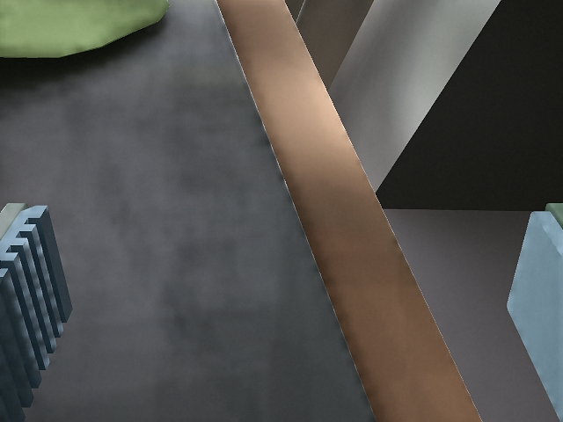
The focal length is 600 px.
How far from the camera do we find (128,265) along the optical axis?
29.2cm

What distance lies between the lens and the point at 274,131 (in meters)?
0.402

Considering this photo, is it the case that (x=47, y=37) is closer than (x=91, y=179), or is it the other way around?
(x=91, y=179)

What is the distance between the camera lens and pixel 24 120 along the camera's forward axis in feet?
1.069

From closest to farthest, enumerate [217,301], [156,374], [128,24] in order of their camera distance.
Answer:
[156,374] → [217,301] → [128,24]

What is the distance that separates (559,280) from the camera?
3.77 inches

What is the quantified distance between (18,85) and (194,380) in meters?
0.195

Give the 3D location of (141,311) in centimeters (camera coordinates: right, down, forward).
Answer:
(-6.5, 4.7, 28.0)

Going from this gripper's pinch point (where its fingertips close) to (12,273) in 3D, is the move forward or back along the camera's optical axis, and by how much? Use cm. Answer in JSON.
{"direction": "back", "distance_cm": 1.8}

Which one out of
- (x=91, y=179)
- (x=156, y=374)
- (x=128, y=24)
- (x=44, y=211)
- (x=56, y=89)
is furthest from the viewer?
(x=128, y=24)

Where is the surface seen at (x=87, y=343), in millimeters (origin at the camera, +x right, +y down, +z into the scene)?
(-85, 58, 265)

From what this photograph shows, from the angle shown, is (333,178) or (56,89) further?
(333,178)

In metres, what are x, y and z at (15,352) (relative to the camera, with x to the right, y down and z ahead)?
(-0.041, 0.022, 0.093)

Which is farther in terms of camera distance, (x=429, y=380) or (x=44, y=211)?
(x=429, y=380)

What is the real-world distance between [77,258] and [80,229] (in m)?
0.016

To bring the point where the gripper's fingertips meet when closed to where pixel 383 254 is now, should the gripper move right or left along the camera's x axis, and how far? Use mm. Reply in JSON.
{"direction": "right", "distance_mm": 61}

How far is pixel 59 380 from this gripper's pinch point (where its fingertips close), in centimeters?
17.9

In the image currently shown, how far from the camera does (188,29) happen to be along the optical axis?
1.339 feet

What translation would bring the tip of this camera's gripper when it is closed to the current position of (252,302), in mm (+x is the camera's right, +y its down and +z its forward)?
(-15, 36, 187)

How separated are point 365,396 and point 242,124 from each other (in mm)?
176

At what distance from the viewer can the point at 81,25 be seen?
1.186 ft

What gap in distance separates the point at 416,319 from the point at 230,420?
0.132 metres

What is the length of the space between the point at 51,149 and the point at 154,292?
9.9 centimetres

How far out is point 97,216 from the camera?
0.303 meters

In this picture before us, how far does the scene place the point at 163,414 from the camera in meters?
0.256

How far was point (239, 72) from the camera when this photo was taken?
397 millimetres

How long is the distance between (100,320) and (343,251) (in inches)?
5.87
